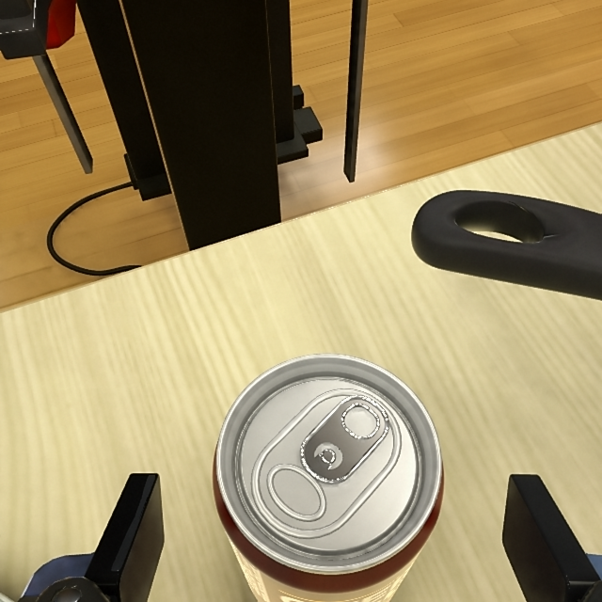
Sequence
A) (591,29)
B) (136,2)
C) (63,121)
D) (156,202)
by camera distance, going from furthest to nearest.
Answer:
(591,29), (156,202), (136,2), (63,121)

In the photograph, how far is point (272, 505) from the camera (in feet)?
0.495

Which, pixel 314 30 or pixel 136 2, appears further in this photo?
pixel 314 30

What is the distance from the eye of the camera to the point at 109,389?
27.8 cm

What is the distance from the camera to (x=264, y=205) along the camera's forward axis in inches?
25.50

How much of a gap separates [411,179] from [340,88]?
31.0 centimetres

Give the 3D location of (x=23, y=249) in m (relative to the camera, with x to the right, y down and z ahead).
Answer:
(-0.524, -0.097, 1.230)

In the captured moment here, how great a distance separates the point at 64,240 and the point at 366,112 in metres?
0.685

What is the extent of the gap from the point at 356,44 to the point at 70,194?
1.008 m

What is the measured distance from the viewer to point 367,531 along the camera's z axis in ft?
0.484

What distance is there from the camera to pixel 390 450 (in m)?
0.158

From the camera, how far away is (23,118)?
1.434 metres

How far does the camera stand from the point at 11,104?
146.2 centimetres

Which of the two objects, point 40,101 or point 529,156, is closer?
point 529,156

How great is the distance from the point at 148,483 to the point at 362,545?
0.051m

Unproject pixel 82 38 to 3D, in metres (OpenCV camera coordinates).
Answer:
(-0.534, -0.642, 1.593)

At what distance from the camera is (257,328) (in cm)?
29.3
